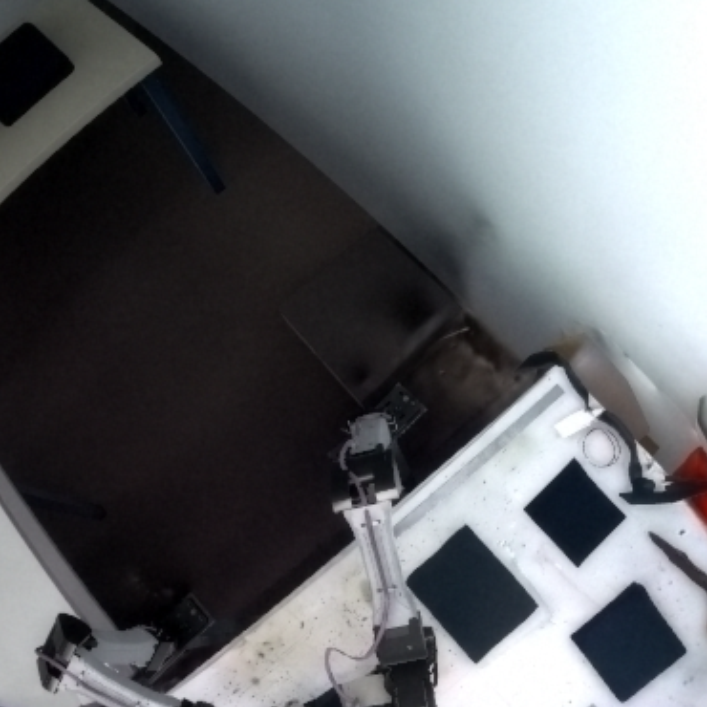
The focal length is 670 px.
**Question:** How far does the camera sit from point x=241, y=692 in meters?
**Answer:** The depth is 1.20 m.

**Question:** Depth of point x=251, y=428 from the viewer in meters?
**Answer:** Roughly 2.22 m from the viewpoint.

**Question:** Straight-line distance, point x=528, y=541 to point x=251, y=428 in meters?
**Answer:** My estimate is 1.22 m.

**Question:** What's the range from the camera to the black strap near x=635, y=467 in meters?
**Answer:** The camera is 1.22 m from the black strap near x=635, y=467.

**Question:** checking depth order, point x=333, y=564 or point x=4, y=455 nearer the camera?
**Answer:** Closer: point x=333, y=564

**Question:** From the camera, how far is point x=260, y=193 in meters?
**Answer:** The camera is 2.54 m from point x=260, y=193.

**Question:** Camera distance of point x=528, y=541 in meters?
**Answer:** It's 1.22 m away.

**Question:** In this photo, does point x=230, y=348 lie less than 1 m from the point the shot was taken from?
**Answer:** Nope.

